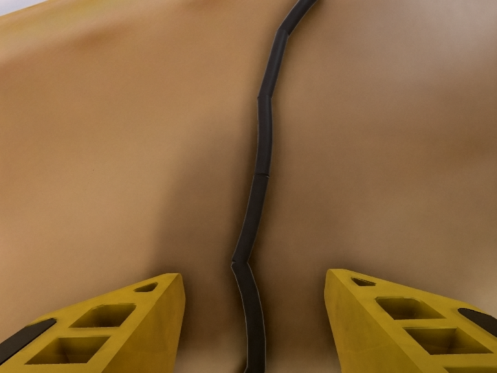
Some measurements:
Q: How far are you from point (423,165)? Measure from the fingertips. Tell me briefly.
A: Distance is 86 millimeters.
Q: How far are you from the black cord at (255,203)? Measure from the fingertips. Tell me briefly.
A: Distance is 29 millimeters.
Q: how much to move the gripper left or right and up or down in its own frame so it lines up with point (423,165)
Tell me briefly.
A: Go 72 millimeters right and 28 millimeters up.
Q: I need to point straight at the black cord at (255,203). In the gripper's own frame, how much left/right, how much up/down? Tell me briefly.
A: Go 1 millimeter to the right and 20 millimeters up.
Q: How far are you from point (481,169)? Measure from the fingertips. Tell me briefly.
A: Distance is 106 millimeters.
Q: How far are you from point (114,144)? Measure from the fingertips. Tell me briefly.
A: Distance is 84 millimeters.
